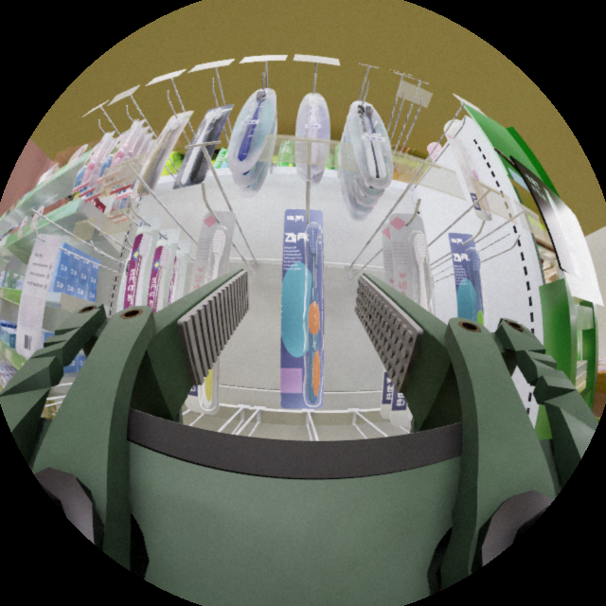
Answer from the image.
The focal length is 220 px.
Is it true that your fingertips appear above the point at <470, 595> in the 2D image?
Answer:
Yes.
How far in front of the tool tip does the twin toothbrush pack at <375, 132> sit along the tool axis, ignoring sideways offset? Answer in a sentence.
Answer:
For the fingertips to be even with the twin toothbrush pack at <375, 132>, the arm must advance 22.2cm.
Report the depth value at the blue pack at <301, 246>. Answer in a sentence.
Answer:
The z-distance from the camera to the blue pack at <301, 246> is 23.3cm.
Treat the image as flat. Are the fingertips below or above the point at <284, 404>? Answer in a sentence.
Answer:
The fingertips appear above the point at <284, 404> in the image.
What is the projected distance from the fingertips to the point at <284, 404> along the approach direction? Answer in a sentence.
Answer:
Projected onto the approach axis, the distance from the fingertips to the point at <284, 404> comes to 4.7cm.
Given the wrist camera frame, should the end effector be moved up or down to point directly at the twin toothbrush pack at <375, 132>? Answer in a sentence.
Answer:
To point right at the twin toothbrush pack at <375, 132>, the image-frame shift for the gripper is up.
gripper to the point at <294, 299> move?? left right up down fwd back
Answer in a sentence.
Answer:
In the tool frame, the point at <294, 299> is offset from the fingertips by 0.9cm to the left, 3.8cm down and 9.7cm forward.
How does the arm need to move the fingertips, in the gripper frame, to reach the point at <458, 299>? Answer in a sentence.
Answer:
The TCP reaches the point at <458, 299> after a tool-frame translation of 20.0cm to the right, 4.1cm down and 10.9cm forward.
